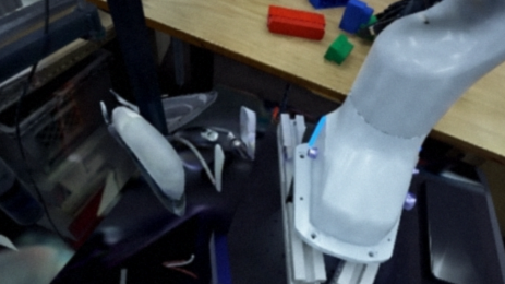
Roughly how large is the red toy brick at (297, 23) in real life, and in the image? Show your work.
Physical span ≈ 12.7 cm
Opposite edges: (267, 18), (324, 28)
Apparent span = √((324 − 267)² + (28 − 18)²) = 58 px
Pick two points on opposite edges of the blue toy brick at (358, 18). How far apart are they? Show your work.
Physical span ≈ 6.1 cm
Opposite edges: (344, 12), (368, 22)
Apparent span = √((368 − 344)² + (22 − 12)²) = 26 px
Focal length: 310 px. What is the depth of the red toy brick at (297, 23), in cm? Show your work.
Depth = focal length × physical span / apparent span = 310 × 12.7 / 58 = 67.9 cm
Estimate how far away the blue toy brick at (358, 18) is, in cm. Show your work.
Depth = focal length × physical span / apparent span = 310 × 6.1 / 26 = 72.7 cm
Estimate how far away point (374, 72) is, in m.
0.329
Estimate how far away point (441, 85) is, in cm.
29.6
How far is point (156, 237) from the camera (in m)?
0.457
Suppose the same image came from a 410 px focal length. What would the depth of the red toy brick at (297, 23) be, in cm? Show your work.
Depth = focal length × physical span / apparent span = 410 × 12.7 / 58 = 89.8 cm
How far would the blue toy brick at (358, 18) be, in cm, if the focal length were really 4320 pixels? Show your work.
Depth = focal length × physical span / apparent span = 4320 × 6.1 / 26 = 1013.5 cm
